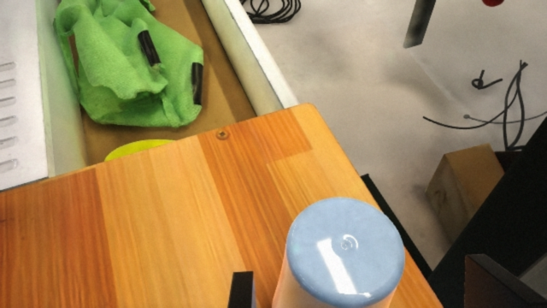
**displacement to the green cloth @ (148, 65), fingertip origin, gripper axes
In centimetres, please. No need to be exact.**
Left 14 cm, up 9 cm, forward 25 cm.

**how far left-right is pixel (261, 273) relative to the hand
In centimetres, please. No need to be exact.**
Left 4 cm.

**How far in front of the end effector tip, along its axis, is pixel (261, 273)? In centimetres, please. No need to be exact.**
4 cm.

